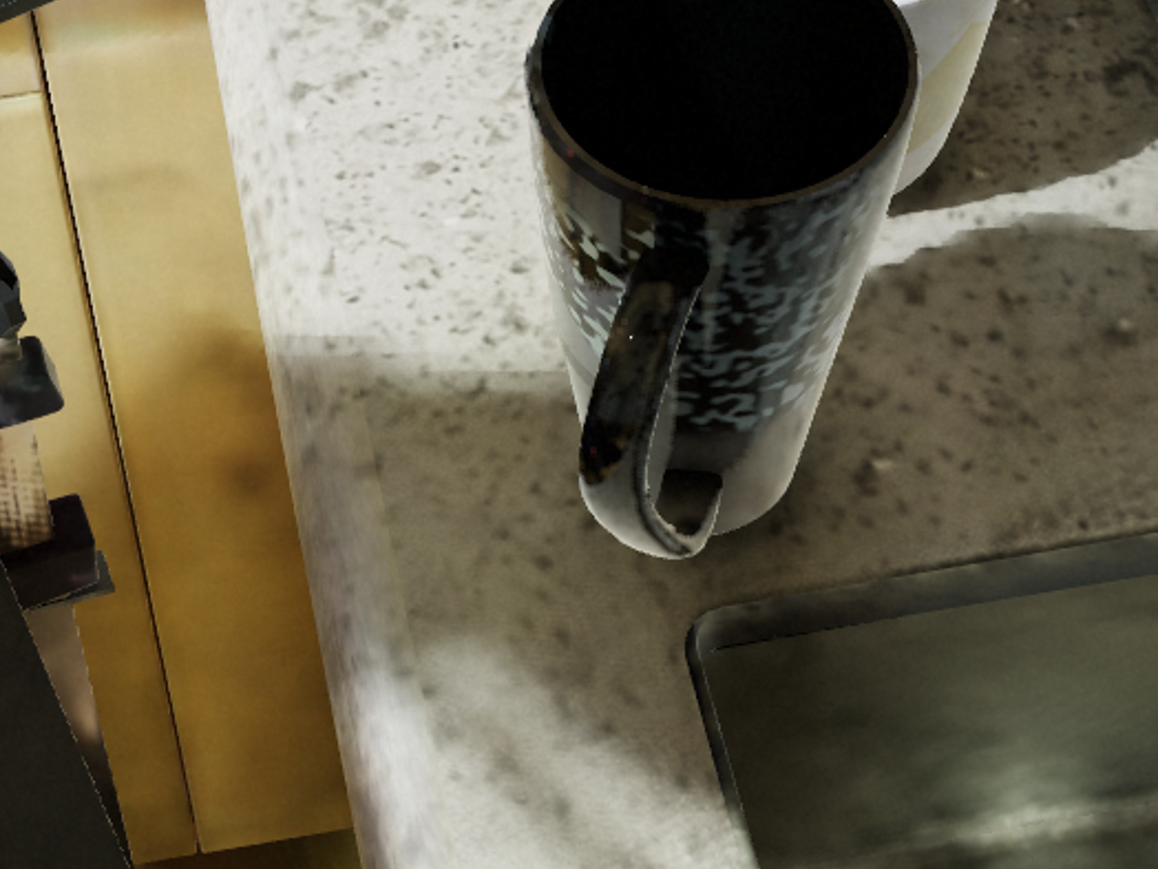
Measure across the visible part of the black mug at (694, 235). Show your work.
Real size ≈ 8.1 cm
Edge pixels: (533, 182), (856, 290)
Size in pixels = √((856 − 533)² + (290 − 182)²) = 341 px
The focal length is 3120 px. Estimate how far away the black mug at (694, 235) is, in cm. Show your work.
Depth = focal length × real size ÷ size in pixels = 3120 × 8.1 ÷ 341 = 74.1 cm
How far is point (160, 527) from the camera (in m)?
1.380
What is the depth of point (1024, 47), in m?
0.919
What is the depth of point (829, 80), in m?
0.750
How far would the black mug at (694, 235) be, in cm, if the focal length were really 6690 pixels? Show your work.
Depth = focal length × real size ÷ size in pixels = 6690 × 8.1 ÷ 341 = 158.9 cm
